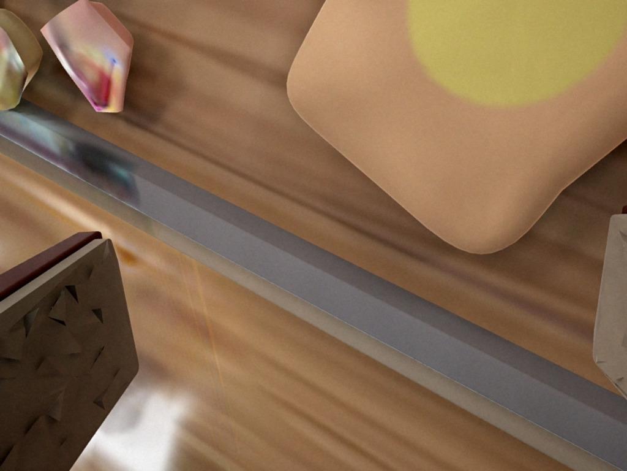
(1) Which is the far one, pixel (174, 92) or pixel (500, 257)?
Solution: pixel (174, 92)
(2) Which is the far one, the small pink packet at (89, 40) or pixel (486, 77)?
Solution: small pink packet at (89, 40)
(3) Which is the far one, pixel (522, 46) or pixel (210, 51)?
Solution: pixel (210, 51)
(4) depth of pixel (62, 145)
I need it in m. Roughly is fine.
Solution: 0.33
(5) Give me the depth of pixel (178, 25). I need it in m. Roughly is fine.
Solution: 0.30
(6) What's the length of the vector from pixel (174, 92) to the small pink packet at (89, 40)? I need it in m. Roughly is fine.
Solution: 0.06
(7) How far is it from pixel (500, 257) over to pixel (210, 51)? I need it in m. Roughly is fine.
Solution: 0.21
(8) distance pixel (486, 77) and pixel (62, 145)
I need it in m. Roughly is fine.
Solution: 0.28
